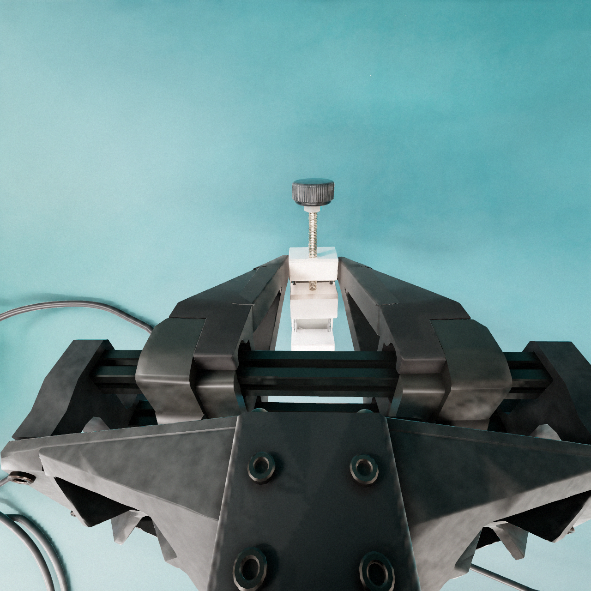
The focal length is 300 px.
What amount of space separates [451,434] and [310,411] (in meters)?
0.057

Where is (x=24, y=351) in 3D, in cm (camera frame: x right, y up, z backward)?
(-23.4, -4.8, -26.3)

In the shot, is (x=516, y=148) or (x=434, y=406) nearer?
(x=434, y=406)

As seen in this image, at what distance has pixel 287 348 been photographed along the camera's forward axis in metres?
0.225

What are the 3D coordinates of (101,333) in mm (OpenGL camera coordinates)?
(-159, -31, -248)

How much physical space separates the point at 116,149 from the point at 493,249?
0.274 metres

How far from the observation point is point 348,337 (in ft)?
0.710

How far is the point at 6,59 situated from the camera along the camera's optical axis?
232 millimetres

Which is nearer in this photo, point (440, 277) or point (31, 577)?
point (440, 277)

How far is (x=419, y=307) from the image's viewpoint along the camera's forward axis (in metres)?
0.090

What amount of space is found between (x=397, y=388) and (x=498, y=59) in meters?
0.215

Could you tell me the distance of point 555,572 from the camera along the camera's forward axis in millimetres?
214

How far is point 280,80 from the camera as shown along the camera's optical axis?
0.203 meters

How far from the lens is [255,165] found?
21.2 centimetres

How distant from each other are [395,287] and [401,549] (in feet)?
0.260

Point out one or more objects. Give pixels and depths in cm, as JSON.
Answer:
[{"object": "coiled cable", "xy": [43, 540], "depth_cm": 27.9}, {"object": "white block holder", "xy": [315, 282], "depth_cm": 15.8}]

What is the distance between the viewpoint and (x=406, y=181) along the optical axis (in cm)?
19.8

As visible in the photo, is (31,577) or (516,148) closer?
(516,148)
